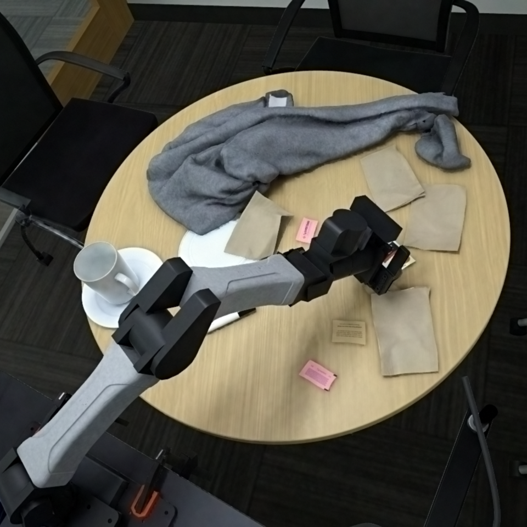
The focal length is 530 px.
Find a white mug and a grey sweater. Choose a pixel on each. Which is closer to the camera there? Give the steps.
White mug: pixel (105, 276), depth ≈ 100.0 cm
Grey sweater: pixel (237, 137), depth ≈ 115.8 cm
Compare the depths: 100.0 < 115.8
Answer: white mug
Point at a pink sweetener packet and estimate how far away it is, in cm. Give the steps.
Position in the image: (313, 371)
Edge pixels: (304, 366), (331, 383)
Apparent size = √((331 − 304)² + (383 − 366)²) = 32 px
Real size ≈ 5.8 cm
Distance = focal length × real size / apparent size = 530 × 5.8 / 32 = 96.1 cm
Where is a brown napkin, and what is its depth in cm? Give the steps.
Position in the image: (413, 337)
Edge pixels: (400, 290), (409, 373)
Apparent size = √((409 − 400)² + (373 − 290)²) = 83 px
Real size ≈ 15.8 cm
Distance = focal length × real size / apparent size = 530 × 15.8 / 83 = 100.9 cm
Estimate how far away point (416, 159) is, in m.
1.148
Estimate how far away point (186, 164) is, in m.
1.151
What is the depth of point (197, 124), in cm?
122.3
